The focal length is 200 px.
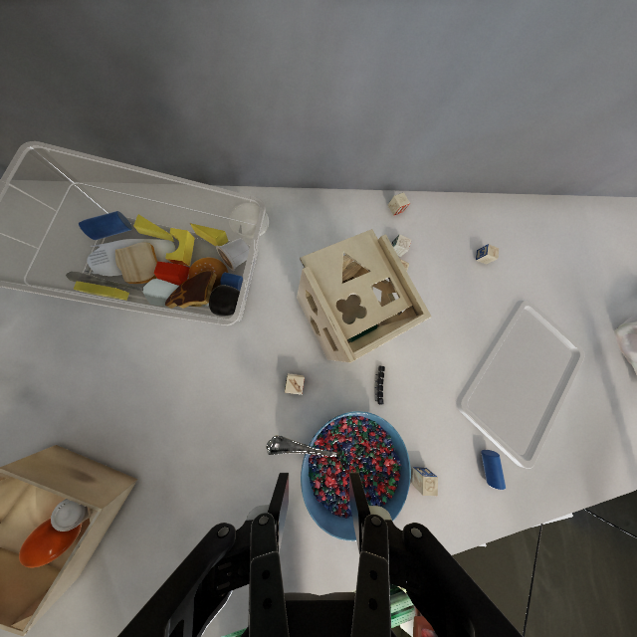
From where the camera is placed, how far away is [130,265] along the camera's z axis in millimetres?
346

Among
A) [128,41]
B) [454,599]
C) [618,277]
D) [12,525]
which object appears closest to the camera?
[454,599]

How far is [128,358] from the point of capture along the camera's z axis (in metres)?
0.337

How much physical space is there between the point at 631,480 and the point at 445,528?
0.490m

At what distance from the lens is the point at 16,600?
237 mm

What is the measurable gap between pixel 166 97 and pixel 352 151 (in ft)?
0.973

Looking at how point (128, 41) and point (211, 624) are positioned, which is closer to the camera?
point (128, 41)

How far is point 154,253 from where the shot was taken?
36.2cm

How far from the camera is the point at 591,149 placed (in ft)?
1.447

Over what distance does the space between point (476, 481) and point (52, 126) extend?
0.939 m

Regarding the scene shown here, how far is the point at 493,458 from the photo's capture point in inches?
15.02

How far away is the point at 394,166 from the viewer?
423 millimetres

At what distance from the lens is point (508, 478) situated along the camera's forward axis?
1.337ft

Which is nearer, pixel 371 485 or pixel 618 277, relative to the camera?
pixel 371 485

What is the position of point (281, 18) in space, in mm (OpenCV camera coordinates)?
(-42, -334, 219)

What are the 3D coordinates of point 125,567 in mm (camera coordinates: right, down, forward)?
(-283, 367, 290)

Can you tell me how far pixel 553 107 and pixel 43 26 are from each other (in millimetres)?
717
